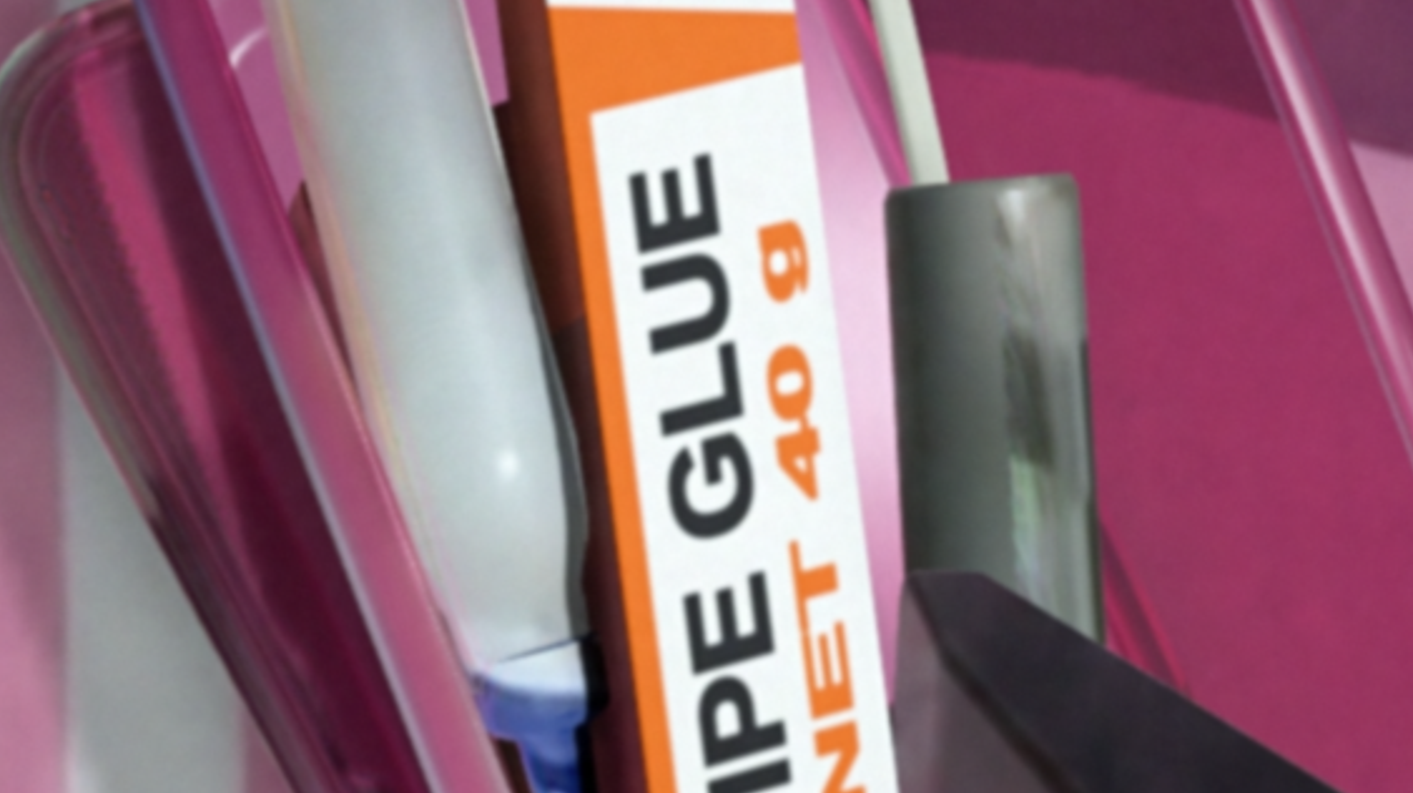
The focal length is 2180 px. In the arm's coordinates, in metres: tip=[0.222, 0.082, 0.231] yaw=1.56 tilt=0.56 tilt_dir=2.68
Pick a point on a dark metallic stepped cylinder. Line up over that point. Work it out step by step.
Dark metallic stepped cylinder: pixel (952, 367)
Spot straight below the gripper: (193, 661)
Gap right in the image ≈ 0.073 m
Gap up in the image ≈ 0.031 m
Image right, in the arm's axes = (cos(yaw), sin(yaw)) = (cos(1.56), sin(1.56)) = (0.011, 1.000)
Image up, in the arm's axes = (-sin(yaw), cos(yaw)) = (-1.000, 0.011)
Move = gap right × image right + gap up × image up = 0.073 × (0.011, 1.000) + 0.031 × (-1.000, 0.011) = (-0.030, 0.073) m
New position = tip + move = (0.222, 0.082) + (-0.030, 0.073) = (0.192, 0.155) m
Length of the move = √((-0.030)² + 0.073²) = 0.079 m
Lined up to begin with (within 0.02 m)? 0.079 ≥ 0.02, so no
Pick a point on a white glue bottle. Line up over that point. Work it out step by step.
White glue bottle: pixel (357, 74)
Spot straight below the gripper: (193, 661)
Gap right in the image ≈ 0.012 m
Gap up in the image ≈ 0.062 m
Image right, in the arm's axes = (cos(yaw), sin(yaw)) = (cos(1.56), sin(1.56)) = (0.011, 1.000)
Image up, in the arm's axes = (-sin(yaw), cos(yaw)) = (-1.000, 0.011)
Move = gap right × image right + gap up × image up = 0.012 × (0.011, 1.000) + 0.062 × (-1.000, 0.011) = (-0.062, 0.013) m
New position = tip + move = (0.222, 0.082) + (-0.062, 0.013) = (0.160, 0.095) m
Length of the move = √((-0.062)² + 0.013²) = 0.063 m
Lined up to begin with (within 0.02 m)? 0.063 ≥ 0.02, so no
